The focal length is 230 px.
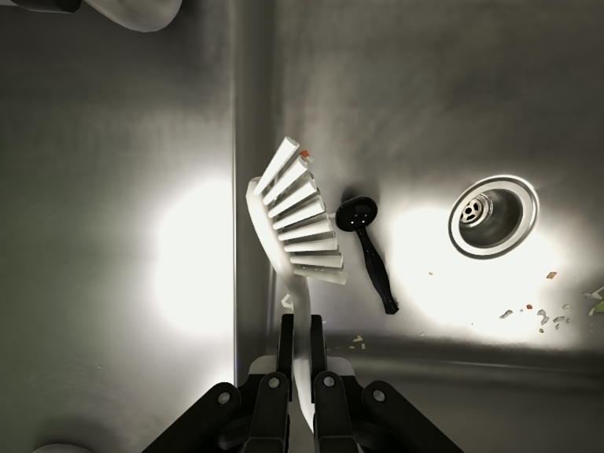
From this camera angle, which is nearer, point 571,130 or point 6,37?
point 6,37

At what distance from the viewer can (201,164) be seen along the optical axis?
0.146 m

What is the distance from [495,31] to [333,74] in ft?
0.588

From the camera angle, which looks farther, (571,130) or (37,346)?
(571,130)

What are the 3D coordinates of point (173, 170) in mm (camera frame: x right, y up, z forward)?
(-81, 35, 148)

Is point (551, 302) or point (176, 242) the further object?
point (551, 302)

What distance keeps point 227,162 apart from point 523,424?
50.9 centimetres

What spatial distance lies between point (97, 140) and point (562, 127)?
0.476 m

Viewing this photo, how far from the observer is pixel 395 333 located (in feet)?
1.274

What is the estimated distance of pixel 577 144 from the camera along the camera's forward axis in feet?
0.974

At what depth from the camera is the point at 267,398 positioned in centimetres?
8.8

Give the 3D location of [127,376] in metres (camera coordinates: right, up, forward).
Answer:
(-0.153, -0.131, 0.205)

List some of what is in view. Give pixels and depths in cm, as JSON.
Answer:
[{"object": "white dish brush", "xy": [281, 234], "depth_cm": 10.2}, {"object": "black kitchen utensil", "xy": [360, 217], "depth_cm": 32.4}]

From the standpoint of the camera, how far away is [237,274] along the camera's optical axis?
17.3cm

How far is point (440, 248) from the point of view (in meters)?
0.347

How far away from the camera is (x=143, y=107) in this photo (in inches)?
5.36

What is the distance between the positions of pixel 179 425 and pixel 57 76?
0.615ft

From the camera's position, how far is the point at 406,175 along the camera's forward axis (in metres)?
0.312
